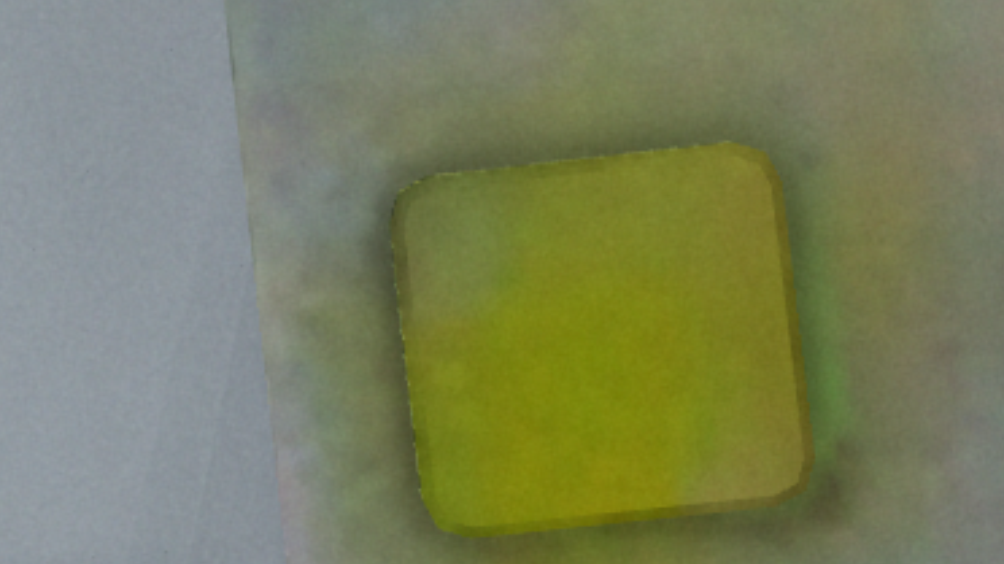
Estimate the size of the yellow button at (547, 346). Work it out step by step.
True size: about 2.7 cm
Endpoints: (405, 363), (798, 318)
Size in pixels = sqrt((798 - 405)^2 + (363 - 318)^2) = 396 px
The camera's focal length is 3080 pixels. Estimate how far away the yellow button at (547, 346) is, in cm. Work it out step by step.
Depth = focal length * true size / size in pixels = 3080 * 2.7 / 396 = 21.0 cm
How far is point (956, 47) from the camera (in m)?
0.215
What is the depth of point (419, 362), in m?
0.213
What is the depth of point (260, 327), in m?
0.216
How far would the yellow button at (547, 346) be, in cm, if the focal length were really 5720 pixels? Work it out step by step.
Depth = focal length * true size / size in pixels = 5720 * 2.7 / 396 = 39.0 cm
